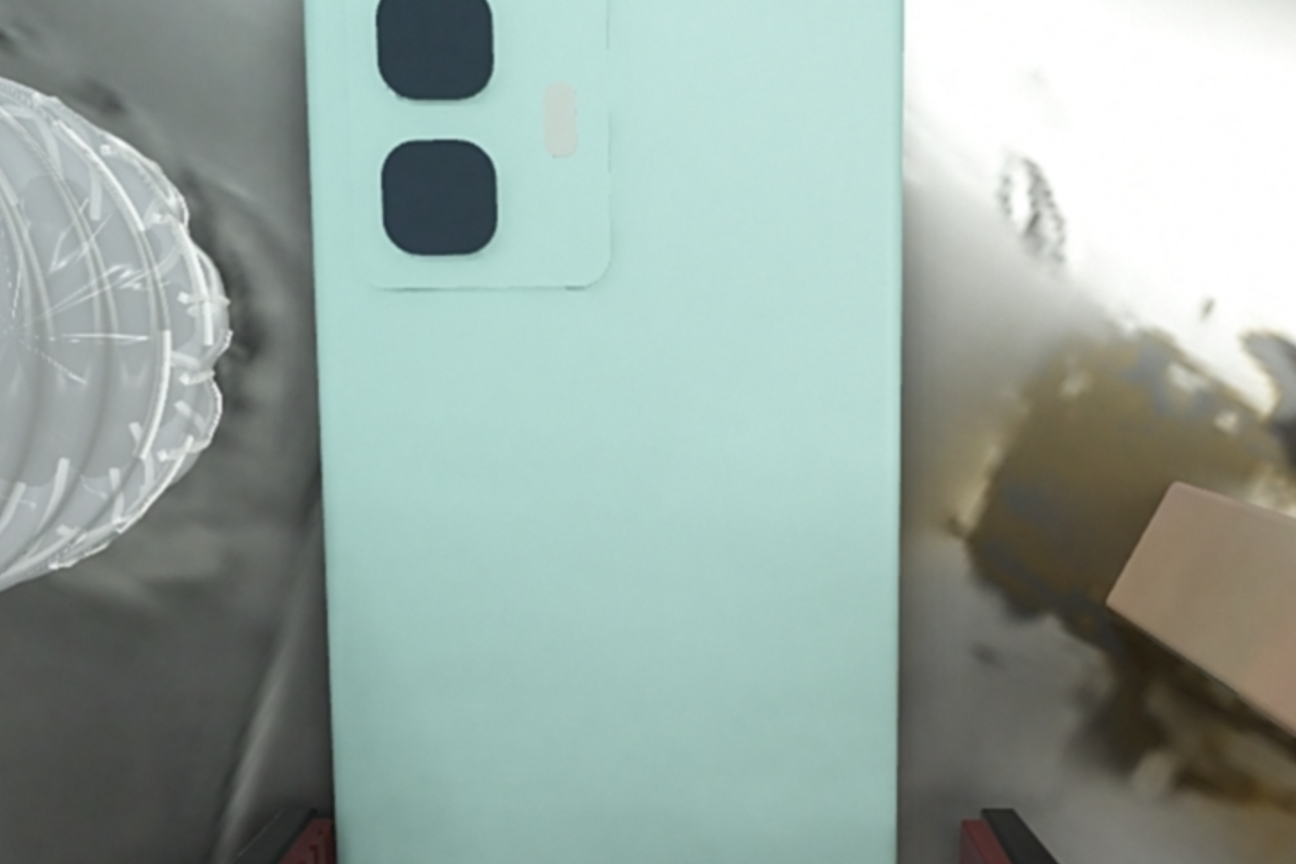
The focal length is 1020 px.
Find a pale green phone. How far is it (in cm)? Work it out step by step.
Location: (586, 487)
Opposite edges: (320, 445), (900, 445)
Size in the image = 900 - 320 = 580 px
Physical size ≈ 7.4 cm
Depth = focal length · physical size / size in the image = 1020 · 7.4 / 580 = 13.0 cm
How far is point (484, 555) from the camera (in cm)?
13.1
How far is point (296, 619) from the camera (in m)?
0.143
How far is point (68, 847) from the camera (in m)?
0.146
